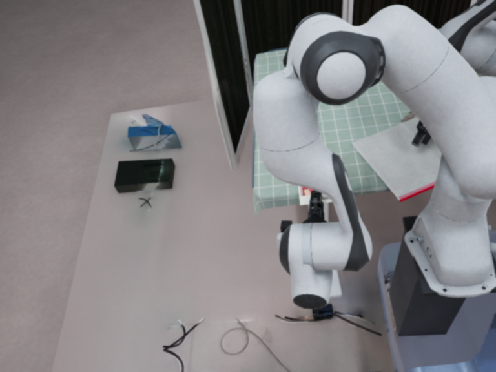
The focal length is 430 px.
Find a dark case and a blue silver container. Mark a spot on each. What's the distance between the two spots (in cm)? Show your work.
Dark case: at (165, 168), depth ≈ 225.1 cm
Blue silver container: at (138, 135), depth ≈ 237.1 cm
Difference in the image plane ≈ 25.3 cm
Depth difference = 237.1 - 225.1 = 12.0 cm
Distance = sqrt(difference in the image plane^2 + depth difference^2) = sqrt(25.3^2 + 12.0^2) = 28.0 cm
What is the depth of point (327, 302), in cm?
88.3
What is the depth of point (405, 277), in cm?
116.2
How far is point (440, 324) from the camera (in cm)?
125.0
